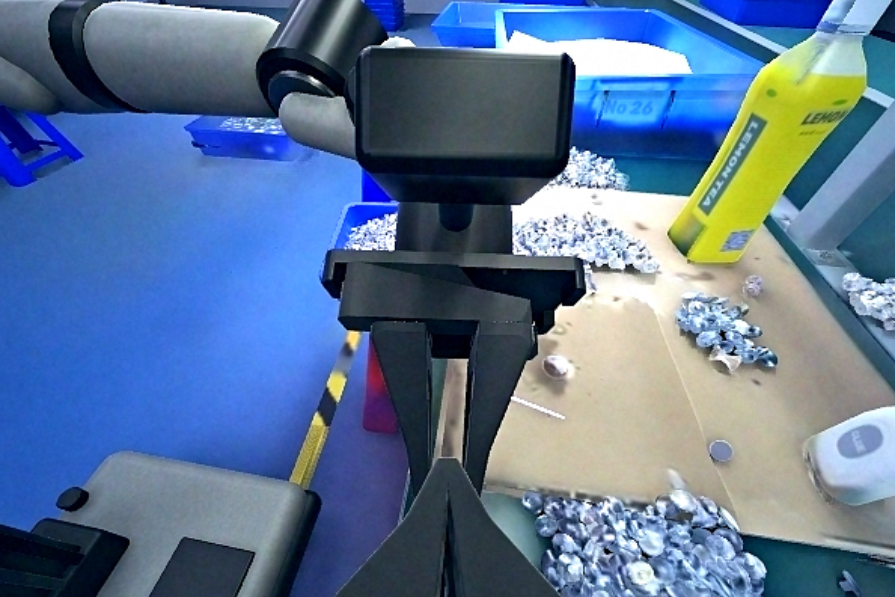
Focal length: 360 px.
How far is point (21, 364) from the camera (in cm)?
119.5
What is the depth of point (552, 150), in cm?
6.7
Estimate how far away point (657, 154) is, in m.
0.588
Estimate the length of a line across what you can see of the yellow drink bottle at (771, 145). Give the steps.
True size ≈ 6.9 cm
Edges: (736, 119), (800, 167)
Size in pixels = √((800 - 736)² + (167 - 119)²) = 80 px
